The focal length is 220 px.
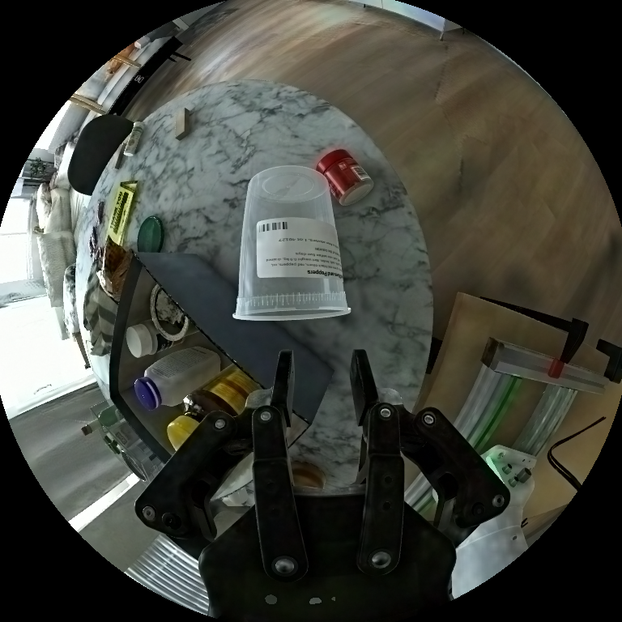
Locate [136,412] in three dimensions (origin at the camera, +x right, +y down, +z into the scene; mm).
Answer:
(-332, 194, 299)

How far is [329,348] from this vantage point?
275 millimetres

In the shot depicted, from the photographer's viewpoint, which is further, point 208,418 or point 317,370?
point 317,370

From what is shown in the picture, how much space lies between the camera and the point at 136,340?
240 millimetres

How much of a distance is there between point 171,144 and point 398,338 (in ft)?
1.720

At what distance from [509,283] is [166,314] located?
4.267 ft

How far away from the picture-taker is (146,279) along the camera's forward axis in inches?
9.37

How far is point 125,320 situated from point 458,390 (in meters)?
0.501

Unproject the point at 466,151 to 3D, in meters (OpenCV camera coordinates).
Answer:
(0.785, -0.806, 0.713)

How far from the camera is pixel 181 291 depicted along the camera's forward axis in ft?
0.662

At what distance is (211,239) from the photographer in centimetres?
29.2

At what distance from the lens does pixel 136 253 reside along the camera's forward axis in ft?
0.632

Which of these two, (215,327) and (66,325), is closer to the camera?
(215,327)

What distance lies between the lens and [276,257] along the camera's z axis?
167 millimetres

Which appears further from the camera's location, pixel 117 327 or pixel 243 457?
pixel 117 327

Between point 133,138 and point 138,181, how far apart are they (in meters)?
0.137

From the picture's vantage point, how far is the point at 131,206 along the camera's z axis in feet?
1.092
